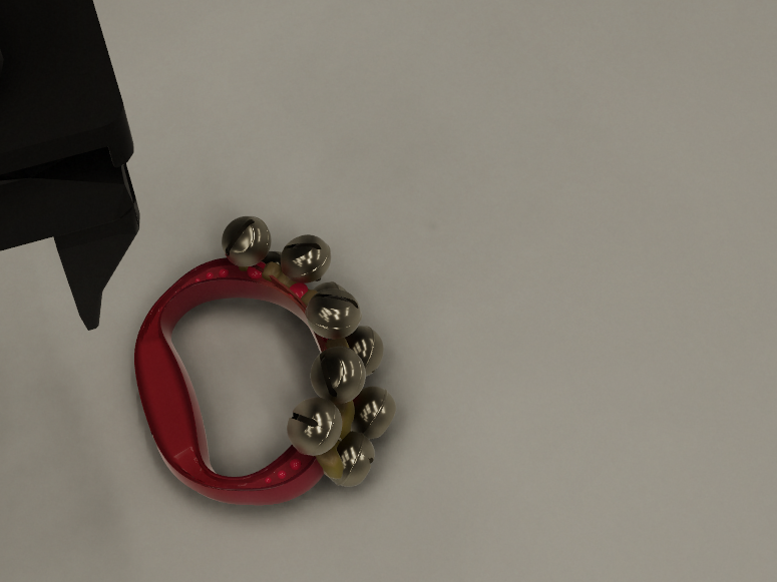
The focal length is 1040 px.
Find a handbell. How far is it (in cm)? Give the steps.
Pixel: (351, 347)
Endpoints: (138, 388), (376, 332)
Apparent span = sqrt((376 - 138)**2 + (388 - 332)**2) = 244 px
Physical span ~ 8.9 cm
Distance from the camera = focal length * physical span / apparent span = 1040 * 8.9 / 244 = 37.9 cm
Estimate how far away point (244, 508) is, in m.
0.364
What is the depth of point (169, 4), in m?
0.540
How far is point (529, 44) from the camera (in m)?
0.496
